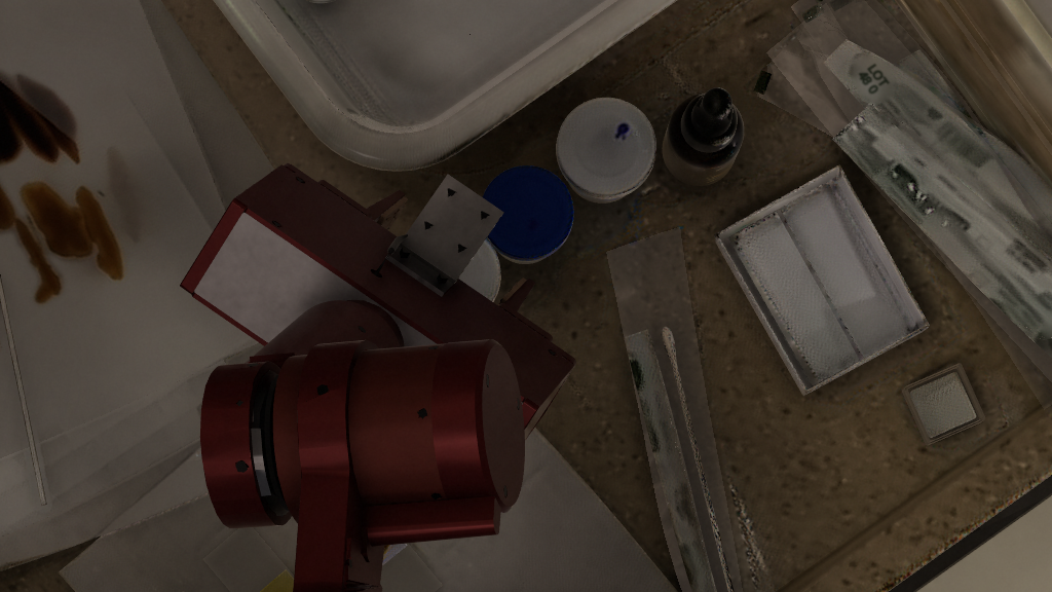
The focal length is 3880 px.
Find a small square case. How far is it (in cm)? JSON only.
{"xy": [938, 414], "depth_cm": 168.7}
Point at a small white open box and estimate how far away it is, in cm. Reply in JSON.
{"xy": [844, 279], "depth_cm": 169.8}
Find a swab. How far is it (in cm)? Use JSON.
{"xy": [672, 353], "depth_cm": 169.1}
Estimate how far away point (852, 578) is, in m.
1.67
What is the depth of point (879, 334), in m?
1.70
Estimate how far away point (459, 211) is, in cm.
153.7
